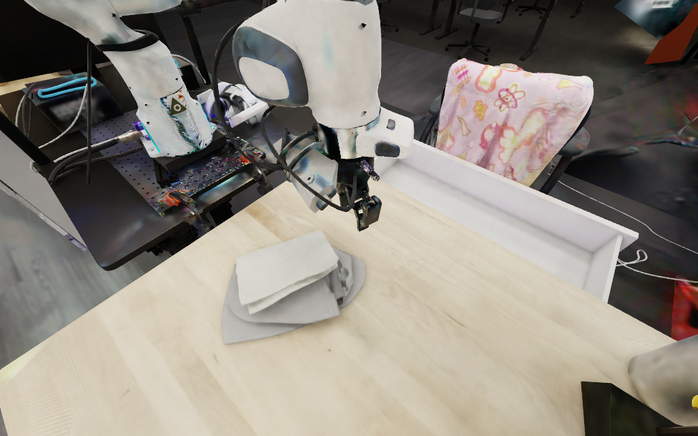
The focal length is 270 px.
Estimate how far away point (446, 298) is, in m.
0.54
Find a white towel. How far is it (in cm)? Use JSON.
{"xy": [312, 249], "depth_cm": 53.6}
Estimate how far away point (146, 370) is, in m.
0.45
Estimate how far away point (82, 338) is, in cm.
48.1
